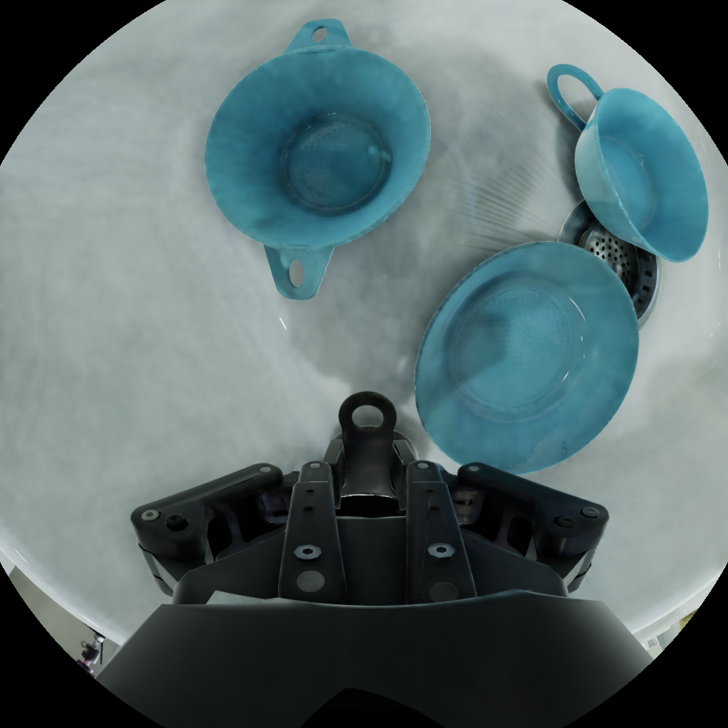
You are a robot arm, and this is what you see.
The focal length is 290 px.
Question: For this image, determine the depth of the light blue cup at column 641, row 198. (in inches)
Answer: 4.0in

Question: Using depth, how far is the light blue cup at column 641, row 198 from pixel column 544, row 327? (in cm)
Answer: 12.5cm

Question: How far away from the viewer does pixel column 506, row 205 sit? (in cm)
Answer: 13.6cm

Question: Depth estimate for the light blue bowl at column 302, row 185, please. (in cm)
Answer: 14.2cm

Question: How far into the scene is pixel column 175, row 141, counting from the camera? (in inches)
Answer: 4.5in

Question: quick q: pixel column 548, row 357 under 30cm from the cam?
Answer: yes

